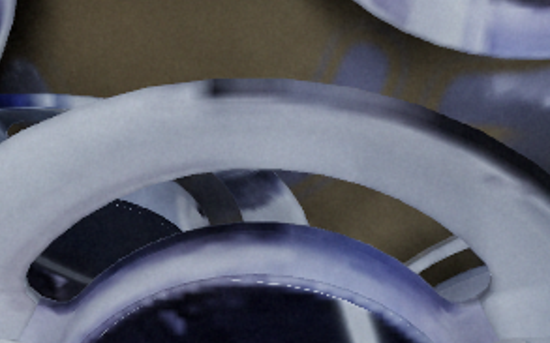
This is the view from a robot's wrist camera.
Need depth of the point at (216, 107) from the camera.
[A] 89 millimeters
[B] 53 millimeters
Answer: A
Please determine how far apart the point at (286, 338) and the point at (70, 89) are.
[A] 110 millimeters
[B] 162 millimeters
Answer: A
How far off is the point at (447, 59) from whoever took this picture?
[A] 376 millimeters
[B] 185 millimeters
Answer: B
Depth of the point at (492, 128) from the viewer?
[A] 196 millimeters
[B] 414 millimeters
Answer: A
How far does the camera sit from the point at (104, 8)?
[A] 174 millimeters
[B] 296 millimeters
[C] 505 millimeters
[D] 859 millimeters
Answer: A
